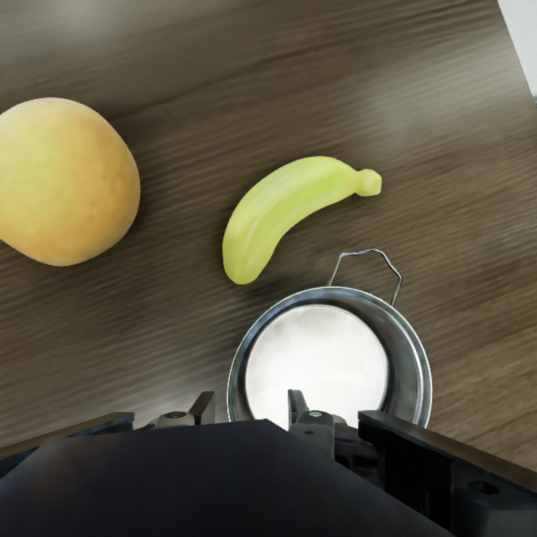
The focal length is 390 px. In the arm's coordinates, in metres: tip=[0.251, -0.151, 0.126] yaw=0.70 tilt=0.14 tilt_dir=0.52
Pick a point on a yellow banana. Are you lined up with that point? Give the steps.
Yellow banana: pixel (254, 250)
Going straight down, the gripper lands at: (245, 394)
Offset right in the image ≈ 0.002 m
Offset up in the image ≈ 0.074 m
Image right, in the arm's axes = (cos(yaw), sin(yaw)) = (cos(0.70), sin(0.70)) = (0.765, 0.644)
Image up, in the arm's axes = (-sin(yaw), cos(yaw)) = (-0.644, 0.765)
Move = offset right × image right + offset up × image up = 0.002 × (0.765, 0.644) + 0.074 × (-0.644, 0.765) = (-0.046, 0.058) m
Target = tip + move = (0.251, -0.151) + (-0.046, 0.058) = (0.205, -0.093) m
Length of the move = √((-0.046)² + 0.058²) = 0.074 m
Lined up (within 0.02 m)? 0.074 ≥ 0.02, so no
